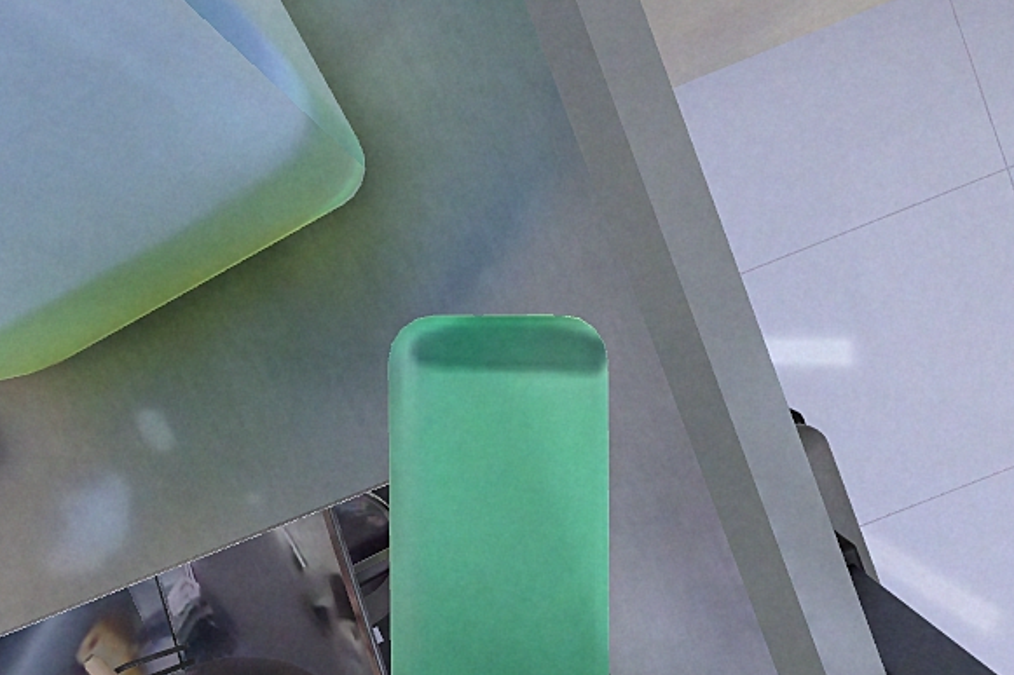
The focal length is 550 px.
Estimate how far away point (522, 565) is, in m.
0.112
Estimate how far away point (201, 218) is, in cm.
17.0
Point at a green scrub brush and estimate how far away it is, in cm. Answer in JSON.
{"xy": [526, 545], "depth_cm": 11.2}
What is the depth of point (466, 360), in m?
0.118
